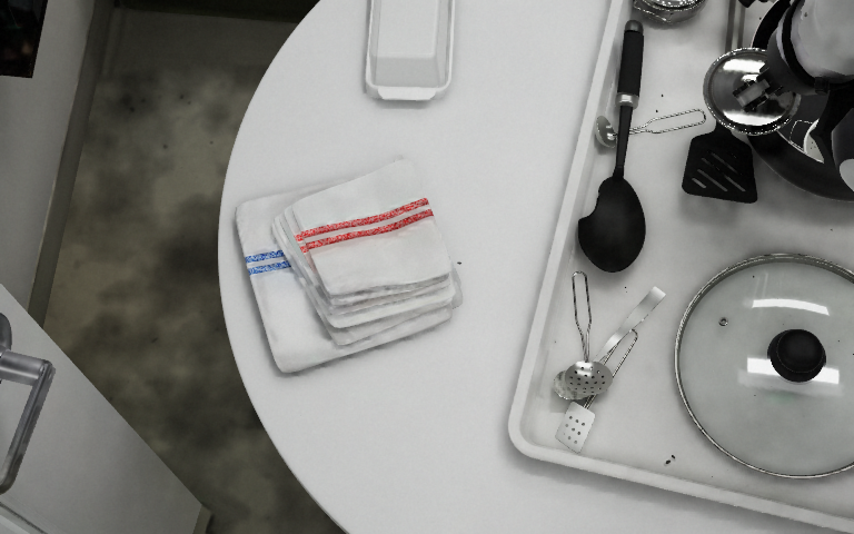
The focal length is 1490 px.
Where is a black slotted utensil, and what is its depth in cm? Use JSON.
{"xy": [714, 140], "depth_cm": 166.5}
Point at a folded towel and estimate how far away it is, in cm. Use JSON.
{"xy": [356, 278], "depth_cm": 156.5}
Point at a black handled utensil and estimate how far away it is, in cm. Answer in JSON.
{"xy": [609, 234], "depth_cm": 163.2}
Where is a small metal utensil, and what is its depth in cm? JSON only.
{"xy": [602, 129], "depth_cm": 167.5}
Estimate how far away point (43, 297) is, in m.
2.385
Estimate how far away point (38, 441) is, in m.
1.543
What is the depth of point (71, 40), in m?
2.416
